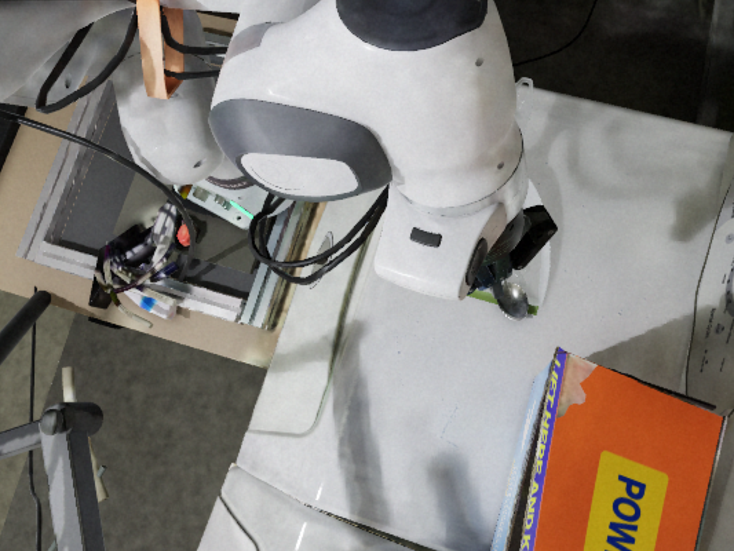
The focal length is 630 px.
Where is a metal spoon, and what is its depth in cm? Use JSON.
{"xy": [518, 300], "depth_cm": 87.7}
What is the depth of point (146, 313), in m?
1.081
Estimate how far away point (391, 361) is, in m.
0.888
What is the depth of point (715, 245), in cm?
83.8
